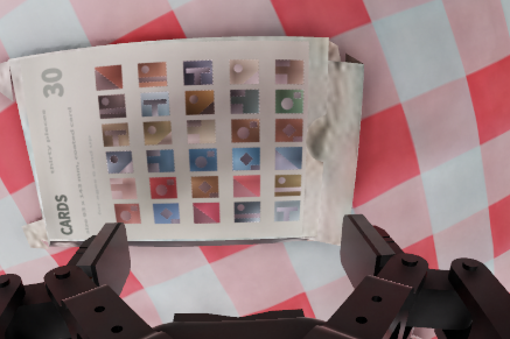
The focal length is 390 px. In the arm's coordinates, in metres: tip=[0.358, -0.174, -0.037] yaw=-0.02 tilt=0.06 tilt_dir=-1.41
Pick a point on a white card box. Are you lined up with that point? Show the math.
White card box: at (113, 141)
Spot straight below the gripper: (232, 206)
Offset right in the picture ~ -0.053 m
Offset up in the picture ~ 0.034 m
Picture right, in the arm's axes = (cos(yaw), sin(yaw)) = (cos(-0.02), sin(-0.02)) = (1.000, -0.020)
Picture up, in the arm's axes = (-sin(yaw), cos(yaw)) = (0.020, 1.000)
Move = offset right * picture right + offset up * picture up = -0.053 * (1.000, -0.020) + 0.034 * (0.020, 1.000) = (-0.052, 0.035) m
New position = tip + move = (0.358, -0.174) + (-0.052, 0.035) = (0.306, -0.139) m
Length of the move = sqrt((-0.052)**2 + 0.035**2) = 0.063 m
Lined up (within 0.02 m)? 0.063 >= 0.02, so no
